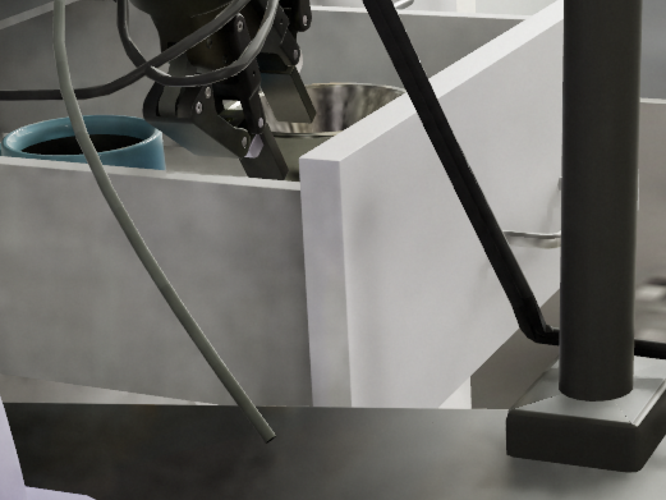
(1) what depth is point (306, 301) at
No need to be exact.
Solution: About 88 centimeters.
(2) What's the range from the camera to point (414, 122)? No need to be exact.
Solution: About 88 centimeters.
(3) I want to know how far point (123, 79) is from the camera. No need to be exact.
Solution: About 82 centimeters.
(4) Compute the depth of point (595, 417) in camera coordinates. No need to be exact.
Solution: About 69 centimeters.
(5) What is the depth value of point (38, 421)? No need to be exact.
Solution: About 76 centimeters.
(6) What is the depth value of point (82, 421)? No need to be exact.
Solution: About 76 centimeters.
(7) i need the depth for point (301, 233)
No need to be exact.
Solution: About 87 centimeters.
